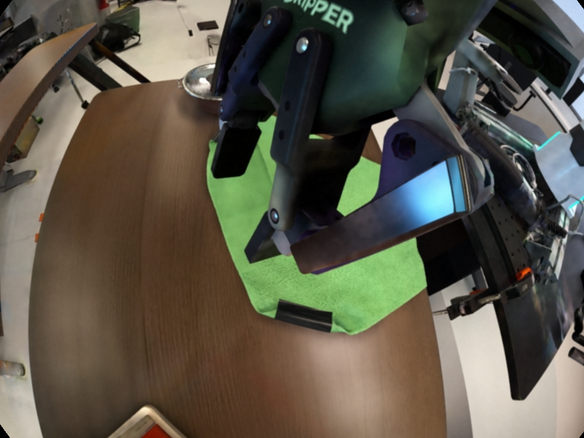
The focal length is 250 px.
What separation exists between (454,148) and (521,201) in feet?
1.278

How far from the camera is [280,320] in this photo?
202mm

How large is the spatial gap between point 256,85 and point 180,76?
1.718 metres

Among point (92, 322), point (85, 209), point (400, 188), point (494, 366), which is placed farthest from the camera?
point (494, 366)

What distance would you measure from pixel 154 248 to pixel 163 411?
0.497ft

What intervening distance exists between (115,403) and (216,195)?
0.755ft

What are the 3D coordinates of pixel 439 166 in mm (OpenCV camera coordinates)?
(26, -9, 37)

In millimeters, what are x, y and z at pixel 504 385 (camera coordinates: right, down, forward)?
(1235, 971, 814)

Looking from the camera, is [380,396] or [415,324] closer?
[380,396]

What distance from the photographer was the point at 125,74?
4.335ft

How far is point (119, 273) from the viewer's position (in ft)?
0.625

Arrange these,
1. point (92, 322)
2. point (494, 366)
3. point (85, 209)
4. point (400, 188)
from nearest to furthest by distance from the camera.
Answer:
point (400, 188) < point (92, 322) < point (85, 209) < point (494, 366)

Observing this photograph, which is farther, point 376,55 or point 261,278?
point 261,278

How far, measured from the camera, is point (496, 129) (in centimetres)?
33.4

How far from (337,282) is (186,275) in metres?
0.139

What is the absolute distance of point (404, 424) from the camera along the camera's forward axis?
167 millimetres

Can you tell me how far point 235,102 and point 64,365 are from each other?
278 millimetres

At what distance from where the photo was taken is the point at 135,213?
0.717 ft

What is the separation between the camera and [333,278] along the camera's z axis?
0.741ft

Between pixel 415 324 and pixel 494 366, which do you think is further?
pixel 494 366

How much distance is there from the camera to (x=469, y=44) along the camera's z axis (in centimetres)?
28.2

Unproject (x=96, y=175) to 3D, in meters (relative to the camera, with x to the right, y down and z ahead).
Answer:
(-0.234, -0.052, 0.227)

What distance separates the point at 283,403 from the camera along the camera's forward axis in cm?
16.9
